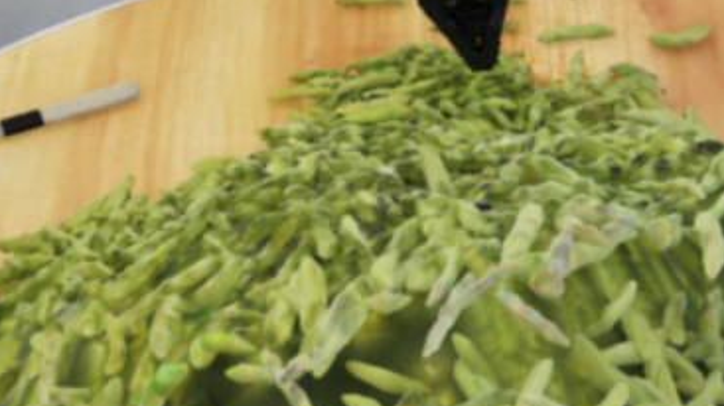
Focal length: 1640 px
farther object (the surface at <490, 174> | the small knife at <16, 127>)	The small knife at <16, 127>.
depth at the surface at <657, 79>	129.6 cm.
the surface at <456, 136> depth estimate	103.5 cm.
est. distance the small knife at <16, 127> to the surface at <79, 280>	27.2 cm.
